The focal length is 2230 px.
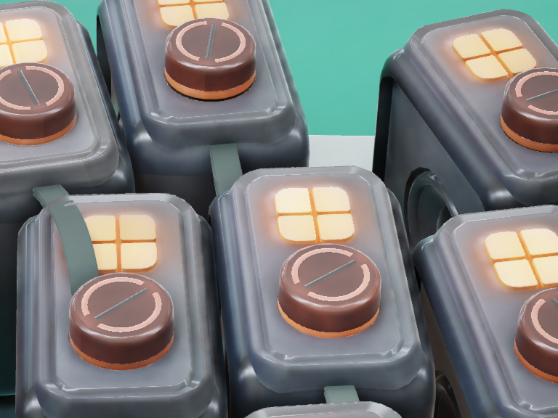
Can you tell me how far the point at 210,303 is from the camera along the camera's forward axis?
58.7cm

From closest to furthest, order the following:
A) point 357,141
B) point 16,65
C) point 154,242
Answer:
1. point 154,242
2. point 16,65
3. point 357,141

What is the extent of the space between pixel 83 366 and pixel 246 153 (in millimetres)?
106

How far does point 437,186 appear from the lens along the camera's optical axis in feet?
2.20

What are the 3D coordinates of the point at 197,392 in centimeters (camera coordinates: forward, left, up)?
(55.6, 2.0, -4.6)

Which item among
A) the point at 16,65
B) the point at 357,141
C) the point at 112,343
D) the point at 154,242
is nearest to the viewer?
the point at 112,343

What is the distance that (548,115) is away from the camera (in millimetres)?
628

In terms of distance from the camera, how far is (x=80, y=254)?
1.927 feet

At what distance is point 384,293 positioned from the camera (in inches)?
23.03

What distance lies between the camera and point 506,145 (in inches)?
24.96

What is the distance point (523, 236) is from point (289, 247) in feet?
0.21

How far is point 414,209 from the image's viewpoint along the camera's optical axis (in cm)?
69.4

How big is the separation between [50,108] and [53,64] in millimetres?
35

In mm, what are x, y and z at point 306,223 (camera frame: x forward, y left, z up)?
(603, -8, -4)

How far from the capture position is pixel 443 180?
2.179ft

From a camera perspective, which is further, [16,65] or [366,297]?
[16,65]

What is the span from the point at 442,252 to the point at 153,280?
82mm

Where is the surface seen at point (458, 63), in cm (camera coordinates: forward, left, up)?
(66.3, -5.4, 4.3)

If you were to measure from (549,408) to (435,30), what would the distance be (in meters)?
0.16

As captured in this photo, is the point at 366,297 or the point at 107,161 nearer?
the point at 366,297

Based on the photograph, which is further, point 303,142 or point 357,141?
point 357,141

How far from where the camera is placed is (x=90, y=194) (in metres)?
0.61

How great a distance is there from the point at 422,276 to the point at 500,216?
1.14 inches
